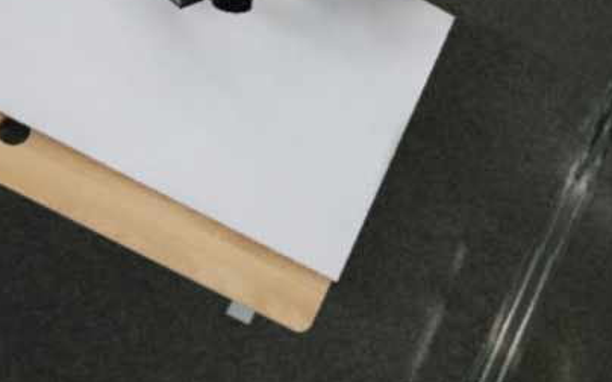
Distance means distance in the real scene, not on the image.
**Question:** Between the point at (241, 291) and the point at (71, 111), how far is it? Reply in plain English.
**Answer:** Close to 0.38 meters.

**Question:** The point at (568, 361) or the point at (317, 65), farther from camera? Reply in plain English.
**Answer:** That's the point at (568, 361).

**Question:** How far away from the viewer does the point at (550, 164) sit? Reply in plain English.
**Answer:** Maybe 2.16 meters.

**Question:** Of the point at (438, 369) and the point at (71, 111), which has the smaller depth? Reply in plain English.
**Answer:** It looks like the point at (71, 111) is nearer.

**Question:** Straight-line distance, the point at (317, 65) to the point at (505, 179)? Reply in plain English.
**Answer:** Looks like 0.91 meters.

